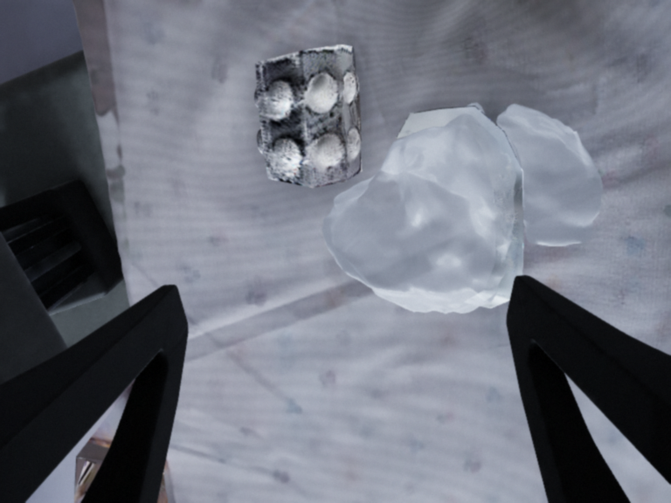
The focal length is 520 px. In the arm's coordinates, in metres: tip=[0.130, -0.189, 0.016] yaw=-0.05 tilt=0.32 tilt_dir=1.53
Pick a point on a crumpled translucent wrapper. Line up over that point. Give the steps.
Crumpled translucent wrapper: pixel (390, 241)
Where the gripper would land: (345, 218)
Error right in the picture ≈ 0.016 m
Error up in the picture ≈ -0.009 m
Picture right, in the arm's axes = (cos(yaw), sin(yaw)) = (cos(-0.05), sin(-0.05)) = (0.999, -0.050)
Picture up, in the arm's axes = (-sin(yaw), cos(yaw)) = (0.050, 0.999)
Move = error right * picture right + error up * picture up = 0.016 * (0.999, -0.050) + (-0.009) * (0.050, 0.999) = (0.016, -0.010) m
New position = tip + move = (0.130, -0.189) + (0.016, -0.010) = (0.146, -0.199) m
Distance to move = sqrt(0.016^2 + (-0.010)^2) = 0.019 m
Lined up to begin with (within 0.02 m)? 0.019 < 0.02, so yes
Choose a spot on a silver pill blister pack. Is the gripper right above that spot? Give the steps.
Silver pill blister pack: pixel (320, 115)
Where the gripper would land: (345, 218)
Error right in the picture ≈ -0.006 m
Error up in the picture ≈ 0.038 m
Picture right, in the arm's axes = (cos(yaw), sin(yaw)) = (cos(-0.05), sin(-0.05)) = (0.999, -0.050)
Picture up, in the arm's axes = (-sin(yaw), cos(yaw)) = (0.050, 0.999)
Move = error right * picture right + error up * picture up = -0.006 * (0.999, -0.050) + 0.038 * (0.050, 0.999) = (-0.004, 0.038) m
New position = tip + move = (0.130, -0.189) + (-0.004, 0.038) = (0.126, -0.151) m
Distance to move = sqrt((-0.004)^2 + 0.038^2) = 0.038 m
Lined up (within 0.02 m)? 0.038 >= 0.02, so no
